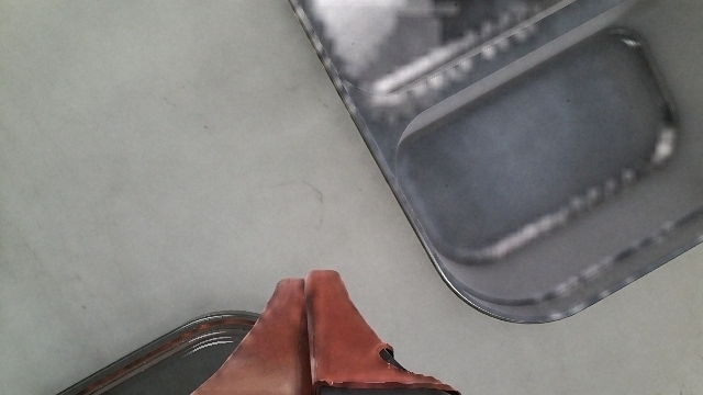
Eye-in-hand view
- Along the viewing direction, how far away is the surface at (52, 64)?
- Approx. 215 millimeters.
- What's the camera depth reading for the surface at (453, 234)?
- Approx. 228 millimeters.
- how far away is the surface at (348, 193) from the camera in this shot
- Approx. 226 millimeters.
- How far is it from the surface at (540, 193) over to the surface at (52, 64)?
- Approx. 218 millimeters.
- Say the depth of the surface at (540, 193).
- Approx. 230 millimeters.
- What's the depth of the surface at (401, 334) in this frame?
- Approx. 230 millimeters.
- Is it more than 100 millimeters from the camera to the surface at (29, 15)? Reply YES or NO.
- YES.
